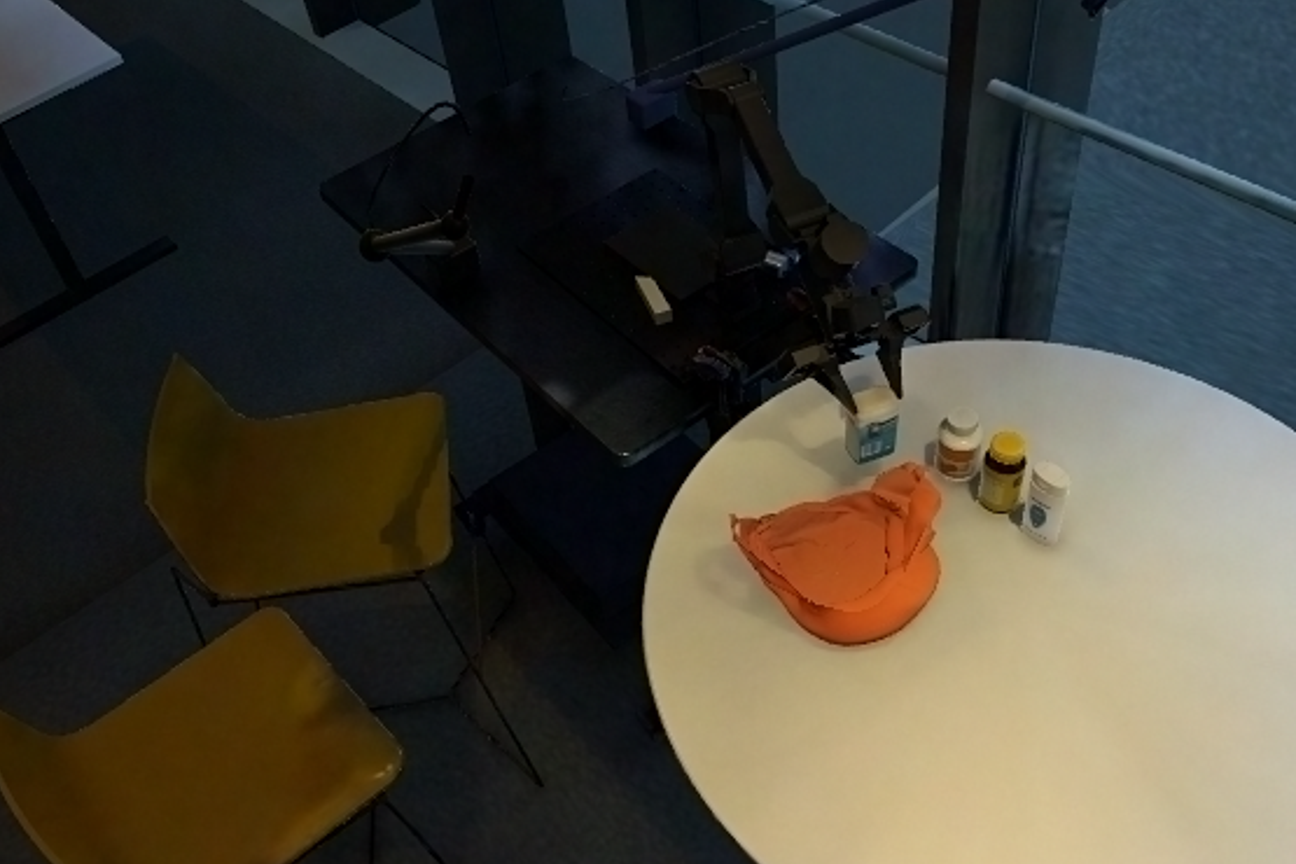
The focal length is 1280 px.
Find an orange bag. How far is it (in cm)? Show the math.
Pixel: (860, 570)
Opposite edges: (768, 588), (931, 540)
Size in the image = sqrt((931 - 768)**2 + (588 - 540)**2) = 170 px
Physical size ~ 20.2 cm
Depth = focal length * physical size / size in the image = 1280 * 20.2 / 170 = 152.1 cm
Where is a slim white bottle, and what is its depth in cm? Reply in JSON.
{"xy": [1044, 533], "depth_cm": 155.4}
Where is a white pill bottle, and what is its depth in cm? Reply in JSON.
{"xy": [953, 456], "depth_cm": 162.2}
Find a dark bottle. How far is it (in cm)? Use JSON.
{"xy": [998, 491], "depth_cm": 158.1}
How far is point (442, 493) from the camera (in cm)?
220.3
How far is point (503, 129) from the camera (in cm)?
246.6
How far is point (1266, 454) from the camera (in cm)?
162.1
